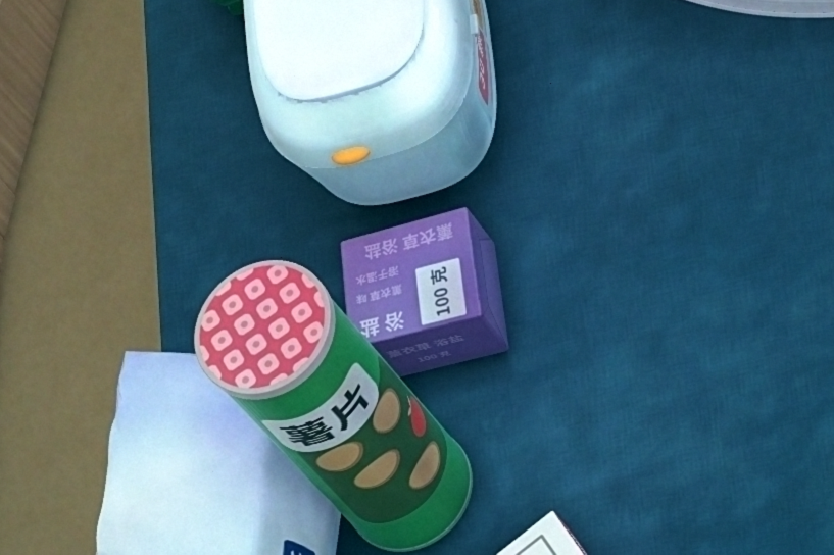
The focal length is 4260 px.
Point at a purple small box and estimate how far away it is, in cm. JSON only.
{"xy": [447, 265], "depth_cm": 218.9}
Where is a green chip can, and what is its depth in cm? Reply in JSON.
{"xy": [328, 418], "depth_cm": 204.3}
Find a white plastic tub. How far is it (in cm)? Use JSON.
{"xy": [323, 15], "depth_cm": 219.0}
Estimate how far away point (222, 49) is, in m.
2.361
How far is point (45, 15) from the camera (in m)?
3.337
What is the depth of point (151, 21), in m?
2.388
